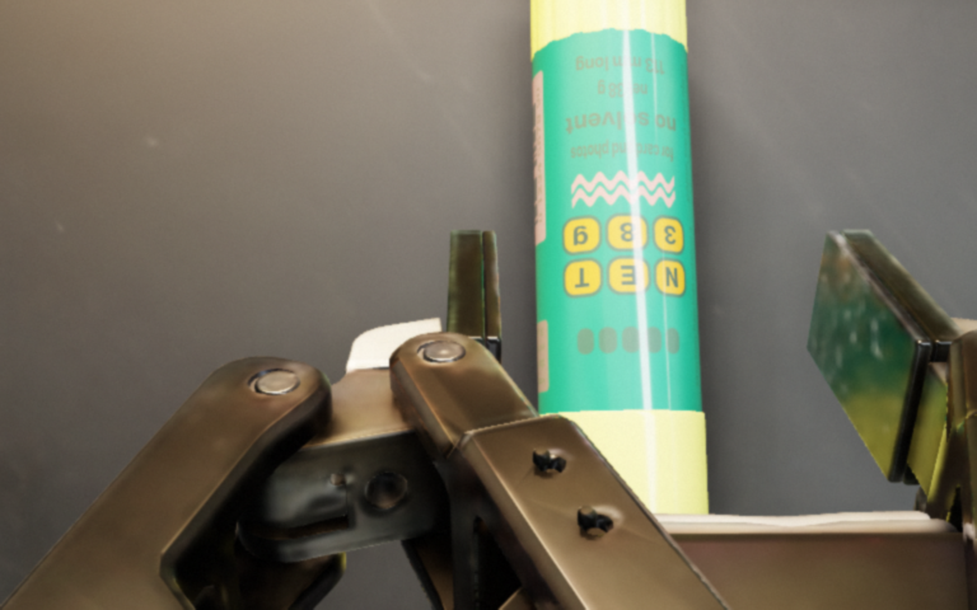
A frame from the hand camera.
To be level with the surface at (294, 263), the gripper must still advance 0.04 meters.
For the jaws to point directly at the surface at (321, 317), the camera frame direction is down.
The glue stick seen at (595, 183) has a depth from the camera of 0.19 meters.
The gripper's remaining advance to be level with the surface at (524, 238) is 0.04 meters.
